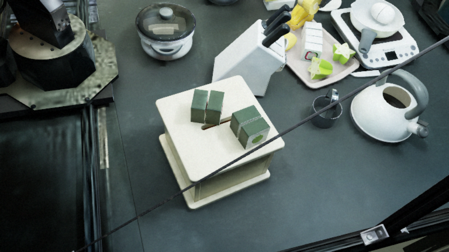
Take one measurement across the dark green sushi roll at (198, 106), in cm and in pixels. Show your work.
Real span: about 4.9 cm
Opposite edges: (196, 122), (201, 89)
Apparent span = sqrt((201 - 196)^2 + (122 - 89)^2) = 33 px
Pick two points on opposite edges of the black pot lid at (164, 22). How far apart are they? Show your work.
Real span: about 12.1 cm
Opposite edges: (135, 22), (195, 22)
Apparent span = 195 - 135 = 60 px
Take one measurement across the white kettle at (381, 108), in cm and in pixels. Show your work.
Real span: about 13.7 cm
Opposite edges: (350, 114), (428, 100)
Apparent span = sqrt((428 - 350)^2 + (114 - 100)^2) = 79 px
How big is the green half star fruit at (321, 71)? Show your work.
Real span: about 4.5 cm
Opposite edges: (309, 66), (329, 74)
Apparent span = sqrt((329 - 309)^2 + (74 - 66)^2) = 22 px
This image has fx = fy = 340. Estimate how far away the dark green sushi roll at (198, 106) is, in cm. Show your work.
Distance = focal length * real span / apparent span = 340 * 4.9 / 33 = 50.5 cm
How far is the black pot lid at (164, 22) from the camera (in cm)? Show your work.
Distance = focal length * real span / apparent span = 340 * 12.1 / 60 = 68.6 cm
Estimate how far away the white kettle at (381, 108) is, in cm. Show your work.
Distance = focal length * real span / apparent span = 340 * 13.7 / 79 = 59.0 cm
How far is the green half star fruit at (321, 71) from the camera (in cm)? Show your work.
Distance = focal length * real span / apparent span = 340 * 4.5 / 22 = 69.5 cm
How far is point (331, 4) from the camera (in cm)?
87.9
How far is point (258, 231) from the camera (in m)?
0.543
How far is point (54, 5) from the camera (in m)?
0.515
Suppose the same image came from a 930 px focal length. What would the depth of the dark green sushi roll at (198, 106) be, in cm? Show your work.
Distance = focal length * real span / apparent span = 930 * 4.9 / 33 = 138.1 cm
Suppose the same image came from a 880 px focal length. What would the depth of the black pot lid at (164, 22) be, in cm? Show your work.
Distance = focal length * real span / apparent span = 880 * 12.1 / 60 = 177.5 cm
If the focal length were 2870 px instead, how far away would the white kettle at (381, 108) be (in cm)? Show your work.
Distance = focal length * real span / apparent span = 2870 * 13.7 / 79 = 497.7 cm
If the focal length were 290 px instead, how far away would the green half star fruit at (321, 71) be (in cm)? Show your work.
Distance = focal length * real span / apparent span = 290 * 4.5 / 22 = 59.3 cm
